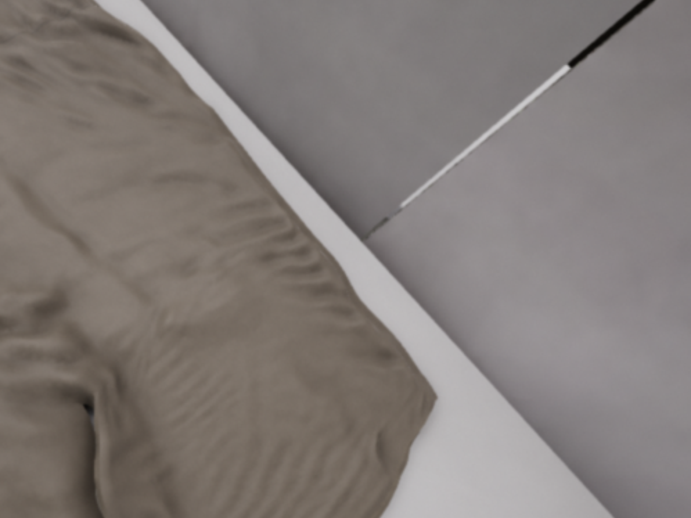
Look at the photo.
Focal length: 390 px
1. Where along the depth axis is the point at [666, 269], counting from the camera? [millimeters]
Approximately 253 millimeters.
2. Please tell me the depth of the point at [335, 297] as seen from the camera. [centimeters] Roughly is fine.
I'd say 31 centimeters.
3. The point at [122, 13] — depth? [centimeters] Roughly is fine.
The point at [122, 13] sits about 33 centimeters away.
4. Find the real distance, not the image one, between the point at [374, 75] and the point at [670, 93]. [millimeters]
Roughly 158 millimeters.
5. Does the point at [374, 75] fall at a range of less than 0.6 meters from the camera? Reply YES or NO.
YES.
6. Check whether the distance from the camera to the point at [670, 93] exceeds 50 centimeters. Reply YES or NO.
NO.
